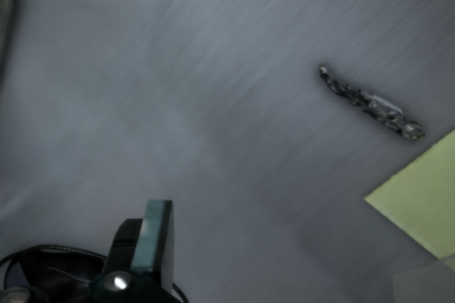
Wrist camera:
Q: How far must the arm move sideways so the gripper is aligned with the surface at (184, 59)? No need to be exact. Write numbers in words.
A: Six centimetres left.
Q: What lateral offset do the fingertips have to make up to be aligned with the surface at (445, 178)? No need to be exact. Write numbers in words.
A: Nineteen centimetres right.
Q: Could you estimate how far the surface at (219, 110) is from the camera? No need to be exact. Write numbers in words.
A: Fifty-three centimetres.
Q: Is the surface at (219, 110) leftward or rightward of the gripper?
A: Left.
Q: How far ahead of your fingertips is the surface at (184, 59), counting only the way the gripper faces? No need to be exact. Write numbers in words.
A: Thirty-six centimetres.
